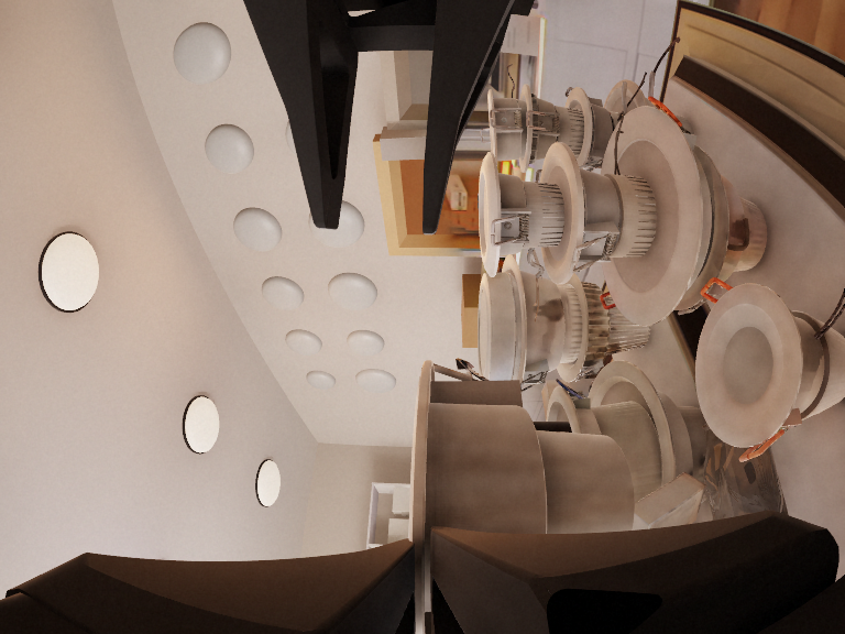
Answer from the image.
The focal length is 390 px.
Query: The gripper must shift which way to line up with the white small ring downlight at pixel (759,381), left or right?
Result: right
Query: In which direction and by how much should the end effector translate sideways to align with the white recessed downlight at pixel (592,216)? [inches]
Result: 4.5 inches to the right
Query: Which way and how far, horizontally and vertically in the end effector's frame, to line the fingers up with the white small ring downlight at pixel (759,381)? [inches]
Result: 7.2 inches to the right, then 1.2 inches up
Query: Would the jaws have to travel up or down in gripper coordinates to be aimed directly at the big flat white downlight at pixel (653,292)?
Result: up
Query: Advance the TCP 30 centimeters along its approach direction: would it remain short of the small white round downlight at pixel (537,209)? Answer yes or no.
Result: no
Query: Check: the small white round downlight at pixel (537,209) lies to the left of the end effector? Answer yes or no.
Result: no
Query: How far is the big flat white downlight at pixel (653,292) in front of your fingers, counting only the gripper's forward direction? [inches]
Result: ~6.4 inches
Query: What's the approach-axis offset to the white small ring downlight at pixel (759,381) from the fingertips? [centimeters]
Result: ~7.2 centimeters
